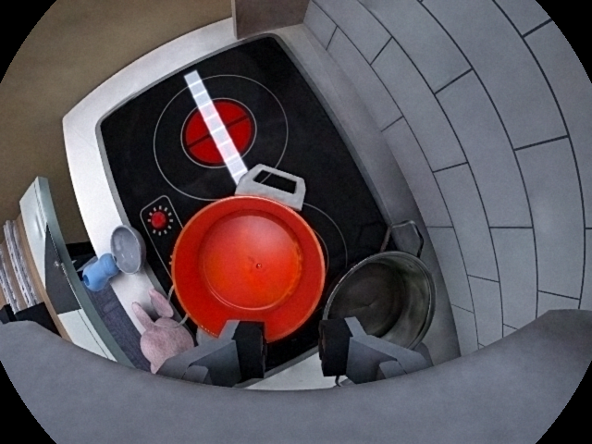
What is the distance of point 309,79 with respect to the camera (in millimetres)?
164

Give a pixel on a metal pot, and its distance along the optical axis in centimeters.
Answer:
(383,294), 17.3 centimeters

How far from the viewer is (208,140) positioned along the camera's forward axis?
15.2cm

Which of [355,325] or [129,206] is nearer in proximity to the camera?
[355,325]

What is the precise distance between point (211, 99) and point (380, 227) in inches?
6.71

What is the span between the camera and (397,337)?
0.167 metres

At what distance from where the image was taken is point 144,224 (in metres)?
0.143

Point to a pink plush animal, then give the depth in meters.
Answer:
(154, 340), 0.122 meters

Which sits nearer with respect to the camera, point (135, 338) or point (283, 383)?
point (283, 383)

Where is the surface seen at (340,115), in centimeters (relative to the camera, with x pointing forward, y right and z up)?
(17.3, 3.8, 9.0)

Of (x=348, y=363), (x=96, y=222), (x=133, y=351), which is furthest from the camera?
(x=133, y=351)

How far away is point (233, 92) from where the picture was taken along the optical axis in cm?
15.4

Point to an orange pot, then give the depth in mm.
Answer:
(257, 257), 154 mm

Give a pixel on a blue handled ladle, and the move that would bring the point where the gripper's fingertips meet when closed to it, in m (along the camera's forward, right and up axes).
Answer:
(133, 245), offset (0.054, -0.122, 0.028)

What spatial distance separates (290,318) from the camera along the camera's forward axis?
129 mm

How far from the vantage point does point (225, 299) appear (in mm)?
150

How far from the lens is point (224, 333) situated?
0.069m

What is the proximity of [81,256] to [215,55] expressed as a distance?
59.5cm

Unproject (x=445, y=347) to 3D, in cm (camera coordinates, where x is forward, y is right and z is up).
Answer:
(19.4, 17.5, -14.7)

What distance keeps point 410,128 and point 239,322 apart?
167 millimetres

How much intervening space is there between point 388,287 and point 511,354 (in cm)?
15.0
